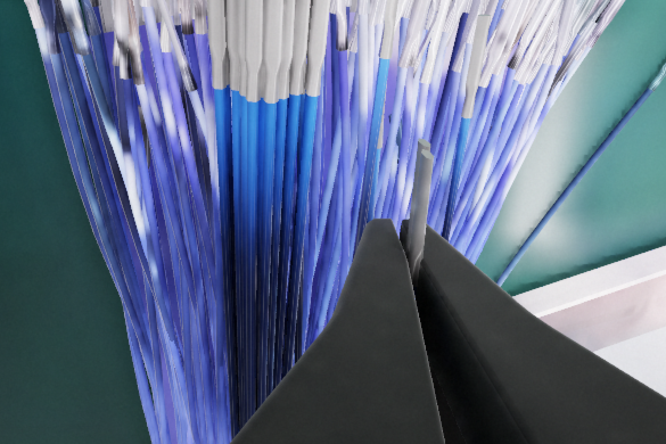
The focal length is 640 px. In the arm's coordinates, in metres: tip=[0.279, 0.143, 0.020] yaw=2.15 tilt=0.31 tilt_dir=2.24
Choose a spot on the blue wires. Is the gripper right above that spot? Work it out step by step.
Blue wires: at (542, 100)
Going straight down, the gripper lands at: (335, 167)
Gap right in the picture ≈ 0.044 m
Gap up in the picture ≈ 0.005 m
Picture right, in the arm's axes = (cos(yaw), sin(yaw)) = (cos(2.15), sin(2.15)) = (-0.547, 0.837)
Picture up, in the arm's axes = (-sin(yaw), cos(yaw)) = (-0.837, -0.547)
Move = gap right * picture right + gap up * picture up = 0.044 * (-0.547, 0.837) + 0.005 * (-0.837, -0.547) = (-0.028, 0.034) m
Goal = tip + move = (0.279, 0.143) + (-0.028, 0.034) = (0.251, 0.177) m
Length of the move = sqrt((-0.028)^2 + 0.034^2) = 0.044 m
Lined up (within 0.02 m)? 0.044 >= 0.02, so no
